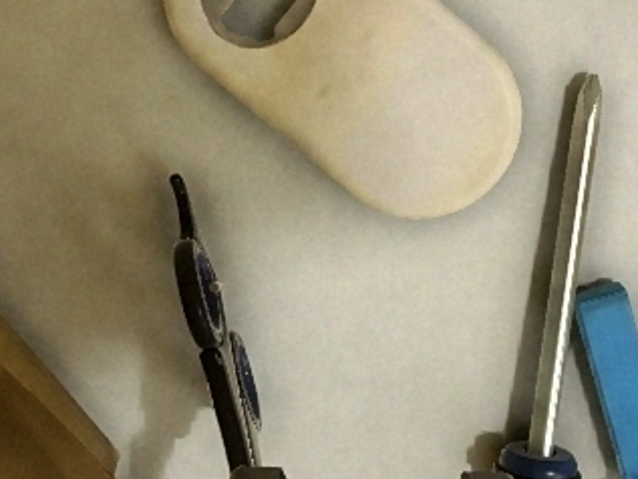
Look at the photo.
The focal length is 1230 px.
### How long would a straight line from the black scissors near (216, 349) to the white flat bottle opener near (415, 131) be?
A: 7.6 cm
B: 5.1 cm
A

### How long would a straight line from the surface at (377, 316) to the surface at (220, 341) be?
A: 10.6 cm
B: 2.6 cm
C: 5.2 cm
C

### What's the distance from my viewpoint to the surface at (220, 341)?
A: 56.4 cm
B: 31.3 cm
B

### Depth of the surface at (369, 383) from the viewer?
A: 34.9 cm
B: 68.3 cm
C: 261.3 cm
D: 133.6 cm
A

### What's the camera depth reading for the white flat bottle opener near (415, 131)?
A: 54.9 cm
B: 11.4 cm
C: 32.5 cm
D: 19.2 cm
C

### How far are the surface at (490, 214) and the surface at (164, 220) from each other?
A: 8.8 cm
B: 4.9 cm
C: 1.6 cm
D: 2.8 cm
A

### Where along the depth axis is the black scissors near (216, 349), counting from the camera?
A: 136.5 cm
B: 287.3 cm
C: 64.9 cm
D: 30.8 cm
D

